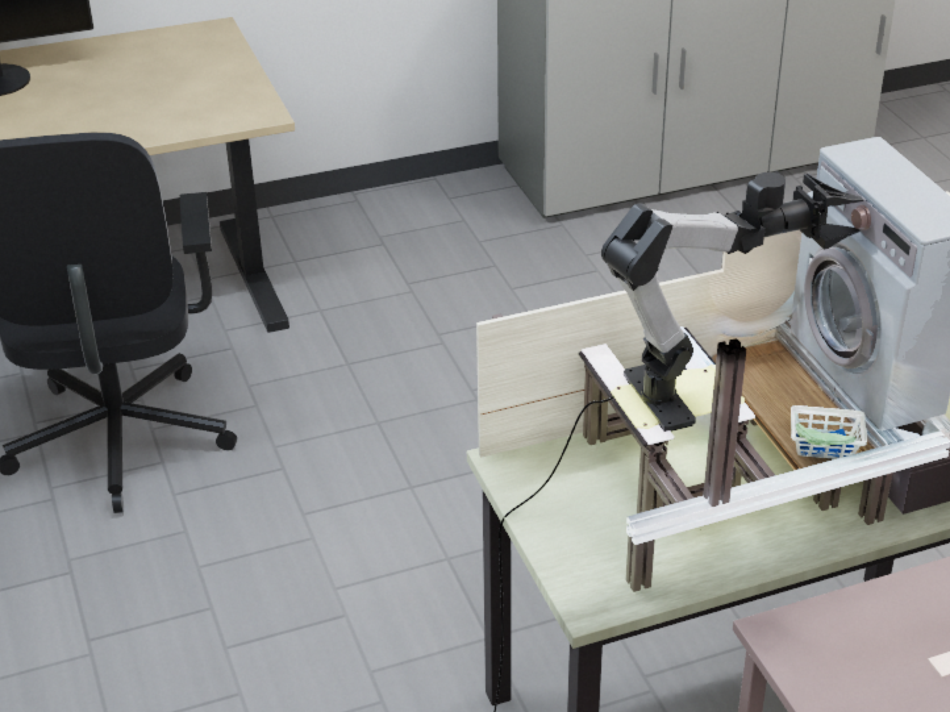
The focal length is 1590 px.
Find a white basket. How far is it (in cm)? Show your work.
Pixel: (799, 408)
Edge pixels: (792, 430), (866, 436)
Size in the image = √((866 − 792)² + (436 − 430)²) = 74 px
Physical size ≈ 14.6 cm
Depth = focal length × physical size / size in the image = 1590 × 14.6 / 74 = 313.7 cm
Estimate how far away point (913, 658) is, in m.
2.911
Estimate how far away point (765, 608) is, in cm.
403.8
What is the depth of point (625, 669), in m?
3.864
